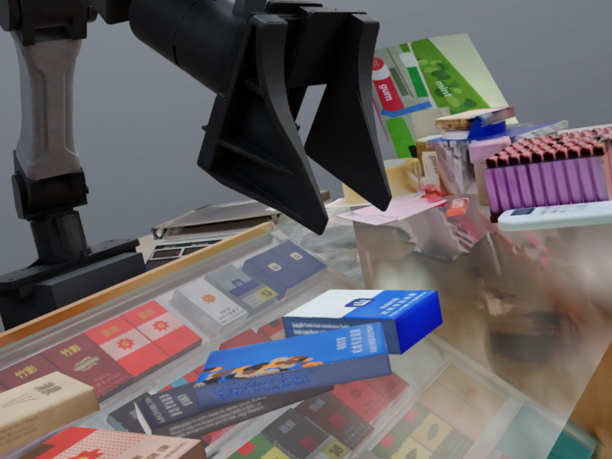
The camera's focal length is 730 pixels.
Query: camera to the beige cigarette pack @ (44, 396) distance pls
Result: The camera is 42.9cm from the beige cigarette pack @ (44, 396).
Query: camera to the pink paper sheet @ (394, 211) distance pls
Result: The camera is 88.0cm from the pink paper sheet @ (394, 211).
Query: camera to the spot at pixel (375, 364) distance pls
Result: The camera is 36.6cm from the spot at pixel (375, 364).
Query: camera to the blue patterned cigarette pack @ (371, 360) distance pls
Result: The camera is 36.6cm from the blue patterned cigarette pack @ (371, 360).
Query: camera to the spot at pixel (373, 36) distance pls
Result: The camera is 47.4cm from the spot at pixel (373, 36).
